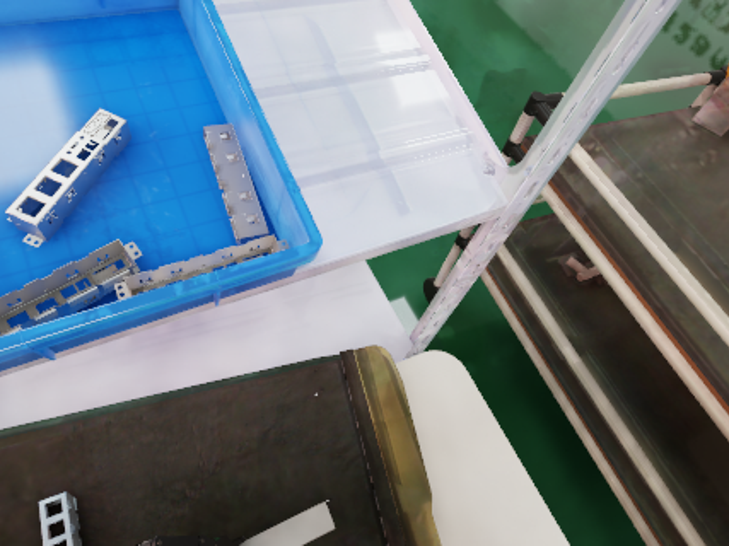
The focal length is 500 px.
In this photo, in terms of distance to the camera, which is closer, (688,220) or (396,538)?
(396,538)

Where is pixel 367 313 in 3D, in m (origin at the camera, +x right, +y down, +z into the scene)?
(0.006, 0.072, 0.895)

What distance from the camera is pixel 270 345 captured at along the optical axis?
0.82 meters

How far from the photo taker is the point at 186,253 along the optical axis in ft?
1.43

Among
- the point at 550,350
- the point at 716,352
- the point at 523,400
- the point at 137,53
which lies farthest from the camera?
the point at 523,400

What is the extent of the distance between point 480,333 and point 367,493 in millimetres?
1144

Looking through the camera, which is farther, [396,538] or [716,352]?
[716,352]

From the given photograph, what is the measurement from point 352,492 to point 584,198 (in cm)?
75.9

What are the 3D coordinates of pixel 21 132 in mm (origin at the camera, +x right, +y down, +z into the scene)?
(-303, -124, 443)

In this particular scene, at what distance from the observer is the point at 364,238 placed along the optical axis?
19.68 inches

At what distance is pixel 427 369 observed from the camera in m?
0.76

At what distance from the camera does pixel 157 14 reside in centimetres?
53.4

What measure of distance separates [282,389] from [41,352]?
14.07 inches

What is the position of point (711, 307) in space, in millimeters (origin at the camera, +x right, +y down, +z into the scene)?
(563, 57, 805)

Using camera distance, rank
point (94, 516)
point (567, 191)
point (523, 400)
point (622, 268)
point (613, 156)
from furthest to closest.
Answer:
1. point (523, 400)
2. point (613, 156)
3. point (567, 191)
4. point (622, 268)
5. point (94, 516)

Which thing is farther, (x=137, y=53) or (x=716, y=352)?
(x=716, y=352)

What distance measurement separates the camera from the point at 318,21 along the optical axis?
0.61m

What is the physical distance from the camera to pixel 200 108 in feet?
1.64

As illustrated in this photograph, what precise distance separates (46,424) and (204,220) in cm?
35.2

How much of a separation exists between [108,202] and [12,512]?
36.5cm

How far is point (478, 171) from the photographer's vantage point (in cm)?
57.4

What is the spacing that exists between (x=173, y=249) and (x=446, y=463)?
46.7 centimetres

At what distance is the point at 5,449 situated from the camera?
1.867ft
